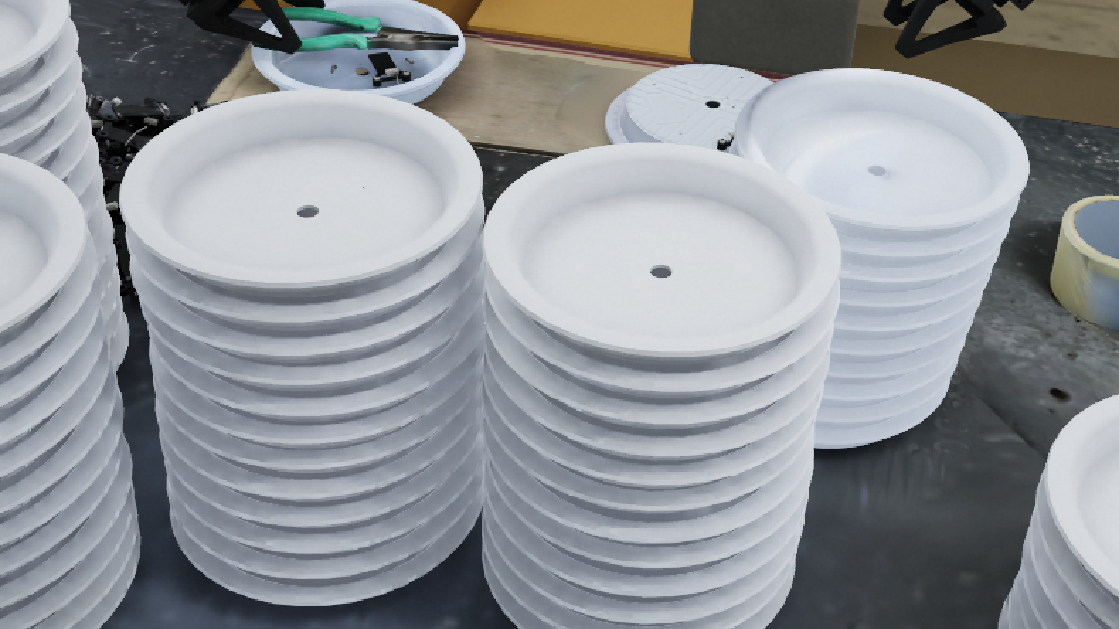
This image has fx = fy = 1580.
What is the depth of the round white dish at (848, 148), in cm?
94.2
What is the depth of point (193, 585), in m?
0.88
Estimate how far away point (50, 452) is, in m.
0.80
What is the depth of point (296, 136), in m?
0.87
